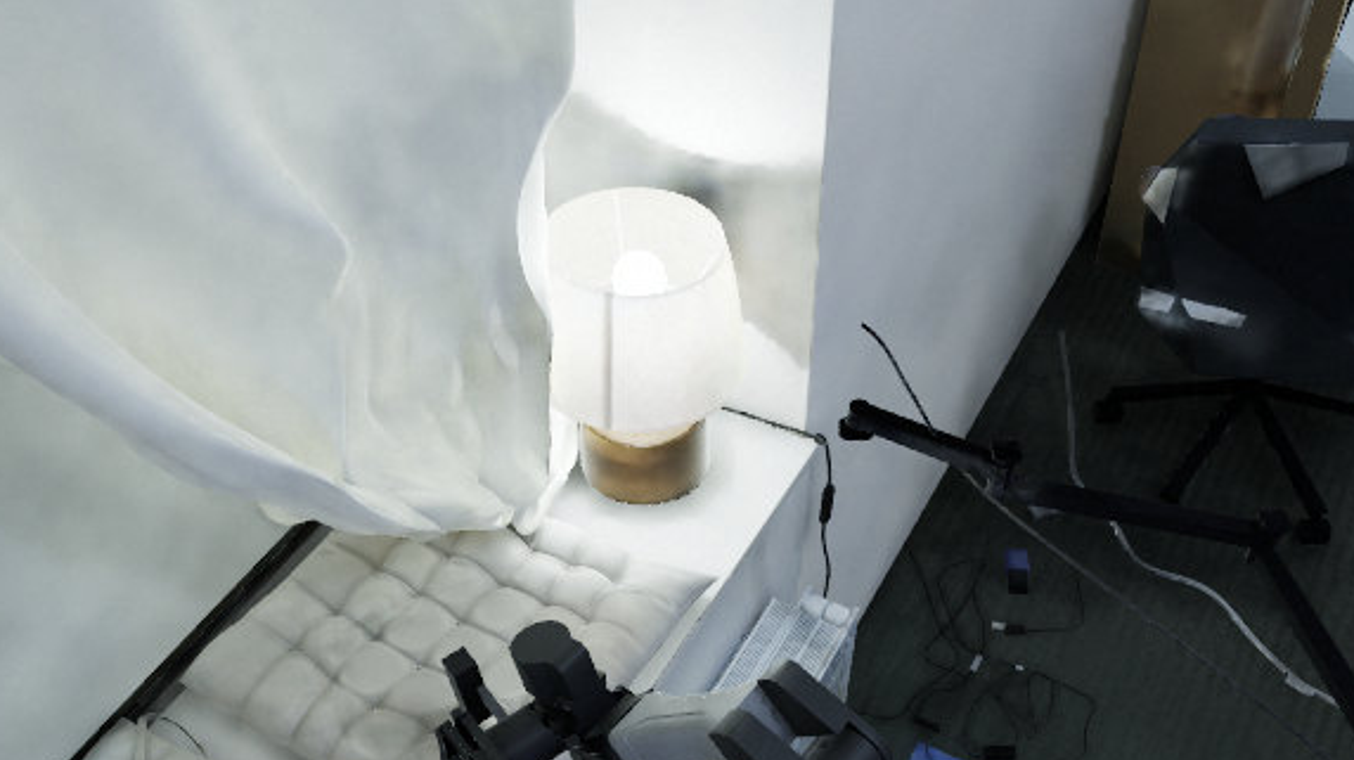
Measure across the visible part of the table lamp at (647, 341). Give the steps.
True size ~ 38.3 cm
Opposite edges: (645, 187), (650, 503)
Size in the image = sqrt((650 - 645)**2 + (503 - 187)**2) = 316 px
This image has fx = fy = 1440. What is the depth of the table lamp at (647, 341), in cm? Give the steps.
Depth = focal length * true size / size in the image = 1440 * 38.3 / 316 = 174.5 cm
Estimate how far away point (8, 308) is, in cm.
92.5
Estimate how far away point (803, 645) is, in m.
1.93
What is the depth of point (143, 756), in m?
1.48
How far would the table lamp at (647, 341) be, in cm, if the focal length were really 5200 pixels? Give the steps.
Depth = focal length * true size / size in the image = 5200 * 38.3 / 316 = 630.3 cm
